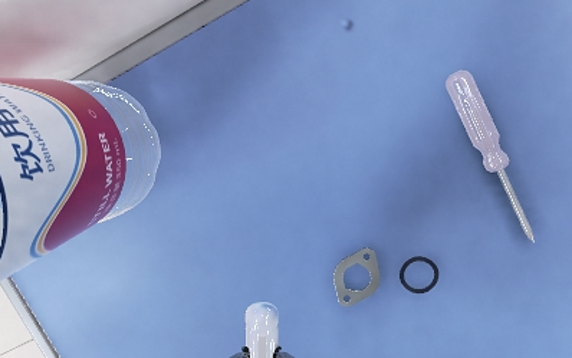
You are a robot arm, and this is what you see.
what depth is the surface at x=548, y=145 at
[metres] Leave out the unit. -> 0.229
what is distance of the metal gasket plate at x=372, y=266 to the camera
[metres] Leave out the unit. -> 0.242
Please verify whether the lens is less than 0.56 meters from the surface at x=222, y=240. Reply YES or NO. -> YES.
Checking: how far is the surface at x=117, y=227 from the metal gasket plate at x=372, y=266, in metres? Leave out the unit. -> 0.124
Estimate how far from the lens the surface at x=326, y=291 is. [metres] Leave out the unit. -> 0.248
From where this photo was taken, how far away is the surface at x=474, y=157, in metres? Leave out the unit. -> 0.232
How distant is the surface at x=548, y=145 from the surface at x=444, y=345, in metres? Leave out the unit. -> 0.102
